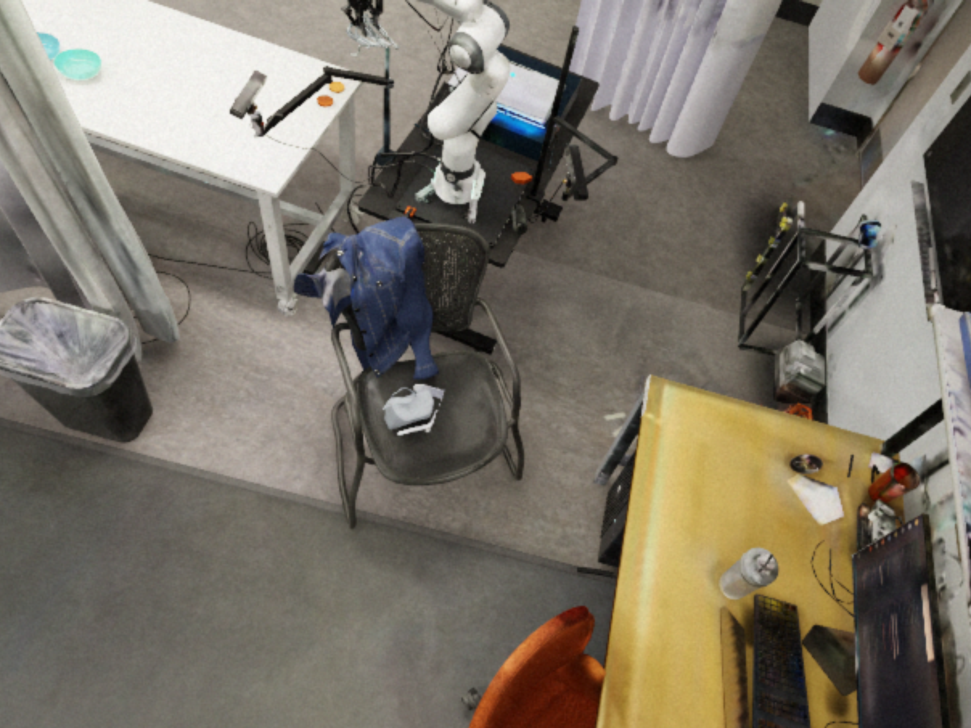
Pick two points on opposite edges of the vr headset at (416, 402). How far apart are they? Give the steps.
Real span ≈ 21.2 cm
Edge pixels: (386, 413), (443, 394)
Span in the image = √((443 - 386)² + (413 - 394)²) = 60 px
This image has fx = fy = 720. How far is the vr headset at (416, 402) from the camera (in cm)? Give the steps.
Distance from the camera = focal length · real span / span in the image = 720 · 21.2 / 60 = 254.4 cm
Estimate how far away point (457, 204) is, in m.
2.663
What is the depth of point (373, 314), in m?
2.301
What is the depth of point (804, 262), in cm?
302.3
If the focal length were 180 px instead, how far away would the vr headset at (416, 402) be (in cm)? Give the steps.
Distance from the camera = focal length · real span / span in the image = 180 · 21.2 / 60 = 63.6 cm
